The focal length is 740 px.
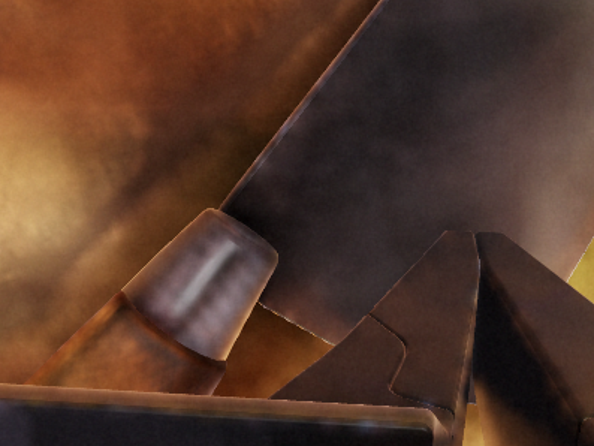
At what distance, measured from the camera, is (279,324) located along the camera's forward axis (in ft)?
0.466

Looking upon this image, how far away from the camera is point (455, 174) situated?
132mm

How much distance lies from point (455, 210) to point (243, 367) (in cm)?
4.9

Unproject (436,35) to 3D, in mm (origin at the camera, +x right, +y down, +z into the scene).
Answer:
(24, -32, 121)

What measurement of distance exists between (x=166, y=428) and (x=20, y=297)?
0.097m

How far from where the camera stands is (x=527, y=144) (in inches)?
5.34

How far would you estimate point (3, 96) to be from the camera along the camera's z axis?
0.387 ft

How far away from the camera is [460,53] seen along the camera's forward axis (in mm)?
124

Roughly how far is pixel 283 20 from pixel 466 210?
0.157 ft

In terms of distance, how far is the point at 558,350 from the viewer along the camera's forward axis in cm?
6.8

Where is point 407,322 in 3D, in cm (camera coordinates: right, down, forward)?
(1.1, 1.0, 7.4)

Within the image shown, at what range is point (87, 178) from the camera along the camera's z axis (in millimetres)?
125

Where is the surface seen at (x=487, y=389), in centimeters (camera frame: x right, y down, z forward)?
(2.4, 2.1, 9.1)

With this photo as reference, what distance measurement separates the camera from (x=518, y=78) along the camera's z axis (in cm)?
13.0

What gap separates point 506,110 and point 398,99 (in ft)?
0.076

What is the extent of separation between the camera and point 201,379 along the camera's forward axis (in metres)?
0.111
